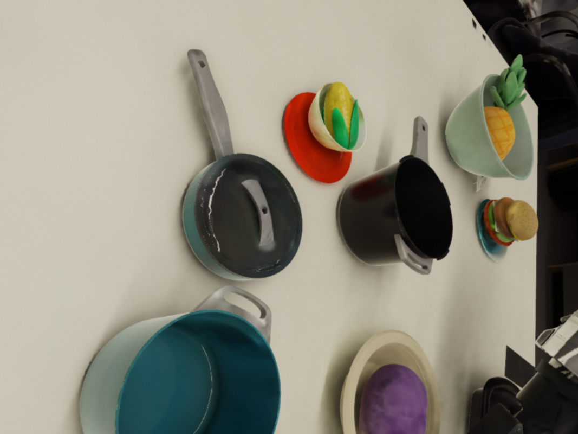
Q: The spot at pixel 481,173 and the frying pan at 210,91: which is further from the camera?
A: the spot at pixel 481,173
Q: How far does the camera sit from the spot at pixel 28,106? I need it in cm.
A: about 32.4 centimetres
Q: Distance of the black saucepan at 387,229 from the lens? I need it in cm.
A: about 45.1 centimetres
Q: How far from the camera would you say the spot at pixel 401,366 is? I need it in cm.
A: about 46.0 centimetres
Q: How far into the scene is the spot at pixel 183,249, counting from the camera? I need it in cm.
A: about 37.9 centimetres
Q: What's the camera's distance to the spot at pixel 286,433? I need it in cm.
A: about 40.7 centimetres
